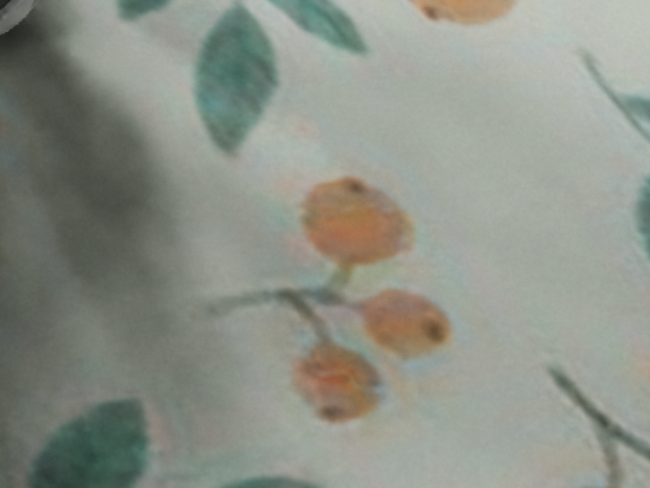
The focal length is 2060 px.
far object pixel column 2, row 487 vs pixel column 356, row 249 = pixel column 356, row 249
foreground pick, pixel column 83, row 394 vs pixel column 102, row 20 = pixel column 83, row 394
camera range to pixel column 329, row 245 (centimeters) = 40.5
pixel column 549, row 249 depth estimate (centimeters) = 42.3
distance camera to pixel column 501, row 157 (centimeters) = 43.5
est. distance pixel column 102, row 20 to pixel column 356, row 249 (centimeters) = 7.2
